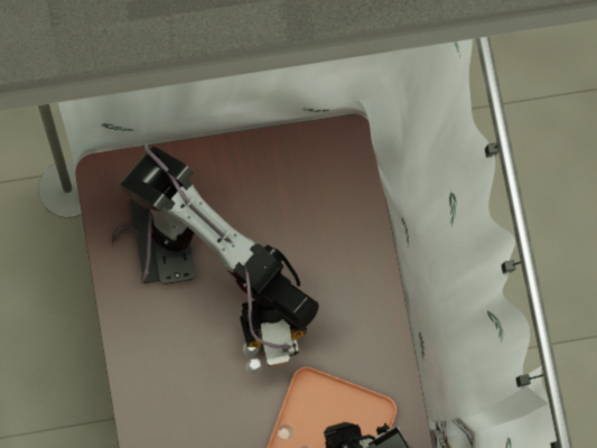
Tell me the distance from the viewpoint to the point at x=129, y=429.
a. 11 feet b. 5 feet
a.
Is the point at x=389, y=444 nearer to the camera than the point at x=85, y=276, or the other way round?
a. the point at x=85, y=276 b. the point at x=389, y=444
b.
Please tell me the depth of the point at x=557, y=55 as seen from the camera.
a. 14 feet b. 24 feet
a.
